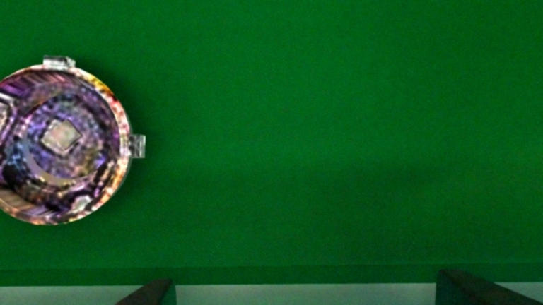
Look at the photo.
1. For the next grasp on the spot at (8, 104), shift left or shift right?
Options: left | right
left
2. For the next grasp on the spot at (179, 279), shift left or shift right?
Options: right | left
left
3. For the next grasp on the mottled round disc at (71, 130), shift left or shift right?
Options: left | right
left
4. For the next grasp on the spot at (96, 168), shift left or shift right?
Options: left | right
left
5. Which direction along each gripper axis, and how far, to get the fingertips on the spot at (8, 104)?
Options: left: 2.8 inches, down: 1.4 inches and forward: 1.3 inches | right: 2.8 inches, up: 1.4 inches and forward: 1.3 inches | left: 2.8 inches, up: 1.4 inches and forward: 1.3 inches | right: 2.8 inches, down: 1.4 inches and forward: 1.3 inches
left: 2.8 inches, up: 1.4 inches and forward: 1.3 inches
